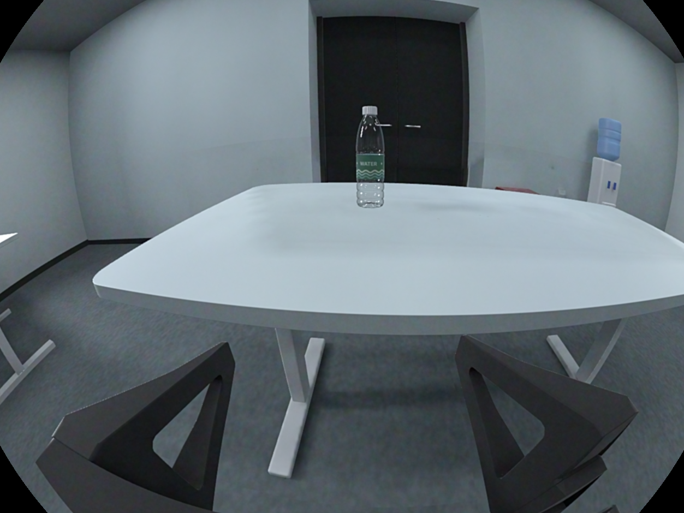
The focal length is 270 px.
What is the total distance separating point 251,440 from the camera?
28.83 inches

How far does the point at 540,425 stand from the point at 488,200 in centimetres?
84.3

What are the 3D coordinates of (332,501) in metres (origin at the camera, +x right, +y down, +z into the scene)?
(-0.029, 0.696, 0.548)

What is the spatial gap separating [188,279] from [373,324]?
0.775ft

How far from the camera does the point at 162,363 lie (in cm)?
101.6

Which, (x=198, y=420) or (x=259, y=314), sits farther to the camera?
(x=259, y=314)

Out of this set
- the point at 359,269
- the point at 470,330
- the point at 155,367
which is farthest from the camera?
the point at 155,367

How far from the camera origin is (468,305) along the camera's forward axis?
24.5 centimetres

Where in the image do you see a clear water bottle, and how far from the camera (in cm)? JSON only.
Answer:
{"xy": [364, 148], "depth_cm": 53.6}

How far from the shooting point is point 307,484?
23.56 inches

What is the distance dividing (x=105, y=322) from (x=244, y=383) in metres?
1.154

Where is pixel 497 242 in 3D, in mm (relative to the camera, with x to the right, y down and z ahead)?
(257, -23, 396)

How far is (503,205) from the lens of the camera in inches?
25.39

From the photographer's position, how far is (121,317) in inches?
51.13

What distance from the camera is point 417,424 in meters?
0.785

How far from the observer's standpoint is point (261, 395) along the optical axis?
91.6 centimetres

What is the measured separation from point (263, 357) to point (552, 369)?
1322 millimetres

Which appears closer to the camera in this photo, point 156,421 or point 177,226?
point 156,421
